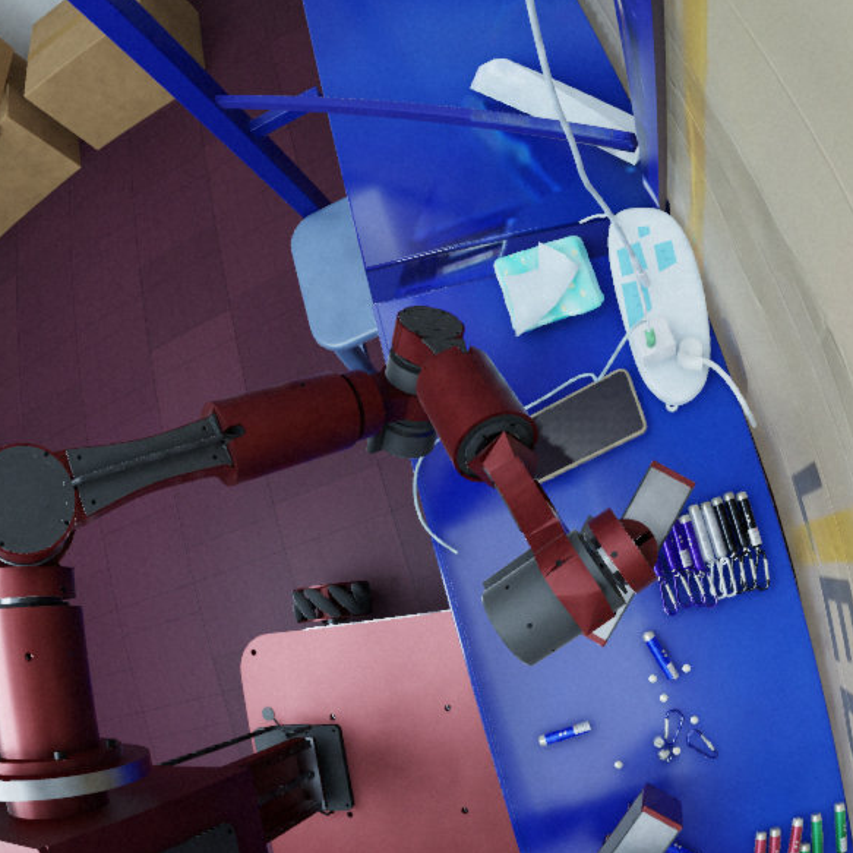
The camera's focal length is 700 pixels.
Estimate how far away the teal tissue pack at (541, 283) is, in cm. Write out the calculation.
Real size ≈ 11.1 cm
Edges: (504, 297), (592, 266)
Size in the image = √((592 − 504)² + (297 − 266)²) = 93 px
Distance = focal length × real size / size in the image = 700 × 11.1 / 93 = 83.5 cm
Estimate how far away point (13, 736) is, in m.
0.425
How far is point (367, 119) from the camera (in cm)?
97.8
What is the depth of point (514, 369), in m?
0.848
